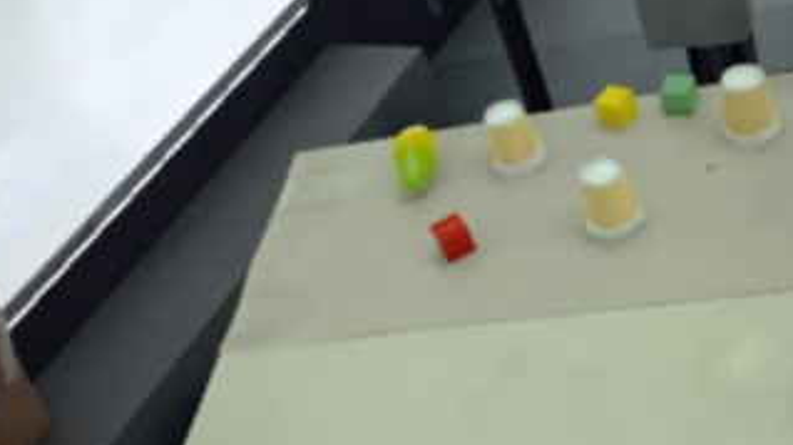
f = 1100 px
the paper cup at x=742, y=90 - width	0.06 m
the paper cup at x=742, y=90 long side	0.10 m
